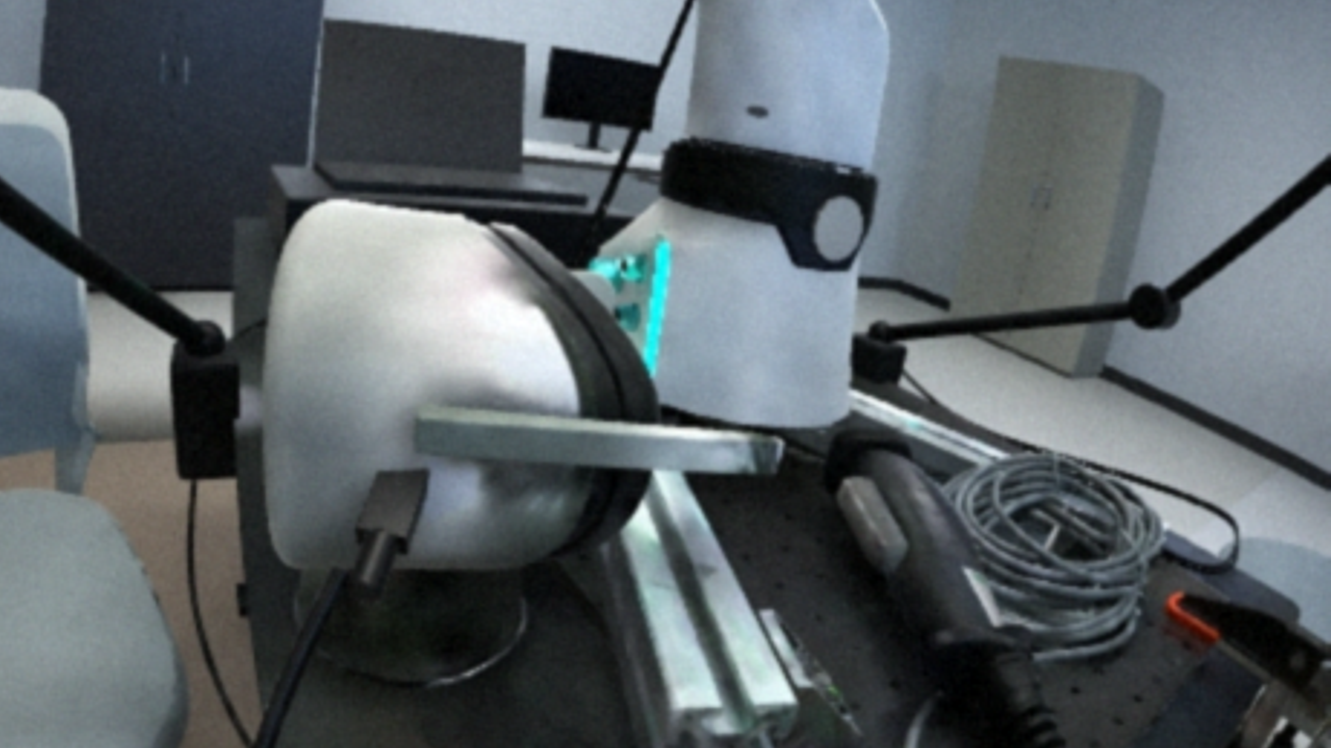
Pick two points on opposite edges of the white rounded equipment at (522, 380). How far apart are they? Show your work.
Actual size ≈ 9.0 cm
Opposite edges: (522, 234), (522, 565)
Size in the image = 565 - 234 = 331 px
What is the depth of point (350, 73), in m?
1.002
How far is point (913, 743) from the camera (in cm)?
21.7
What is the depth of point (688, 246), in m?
0.382
